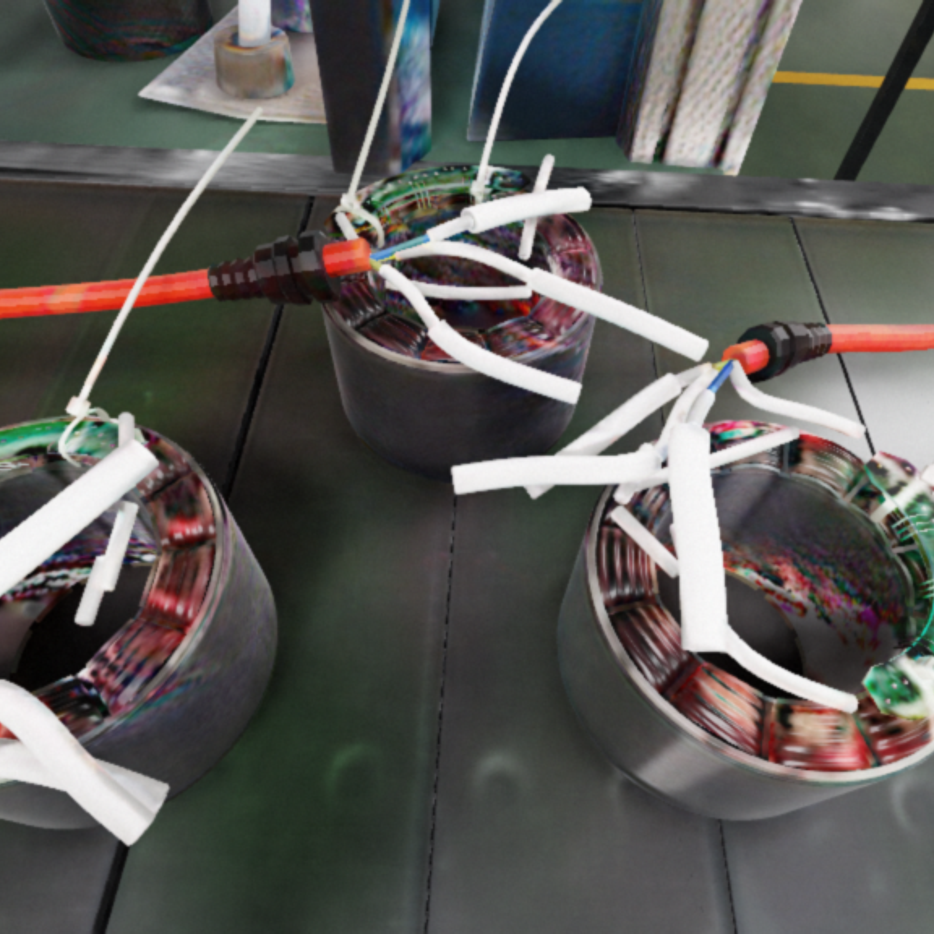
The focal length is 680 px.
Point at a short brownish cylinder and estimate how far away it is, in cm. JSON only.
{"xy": [231, 75], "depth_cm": 46.9}
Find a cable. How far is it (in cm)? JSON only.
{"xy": [790, 338], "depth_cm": 21.9}
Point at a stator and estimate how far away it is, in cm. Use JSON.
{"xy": [448, 227], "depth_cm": 22.8}
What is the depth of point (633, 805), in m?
0.239
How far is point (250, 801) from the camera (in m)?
0.236
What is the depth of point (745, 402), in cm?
34.4
